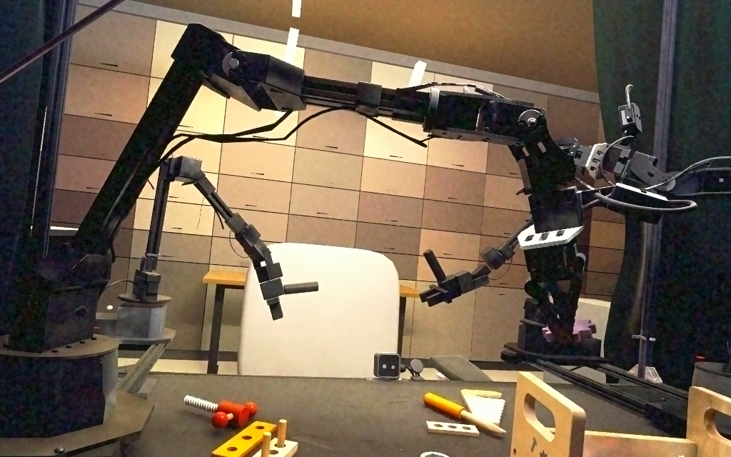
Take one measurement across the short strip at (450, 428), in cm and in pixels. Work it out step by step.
True size ≈ 7.2 cm
Edge pixels: (426, 426), (478, 431)
Apparent size = sqrt((478 - 426)^2 + (431 - 426)^2) = 52 px
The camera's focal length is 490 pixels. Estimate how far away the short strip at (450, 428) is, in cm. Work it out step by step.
Distance = focal length * true size / apparent size = 490 * 7.2 / 52 = 67.8 cm
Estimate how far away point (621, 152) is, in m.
0.86
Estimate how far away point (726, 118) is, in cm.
96.2
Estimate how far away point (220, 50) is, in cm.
48.1
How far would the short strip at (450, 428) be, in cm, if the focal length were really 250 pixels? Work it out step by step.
Distance = focal length * true size / apparent size = 250 * 7.2 / 52 = 34.6 cm
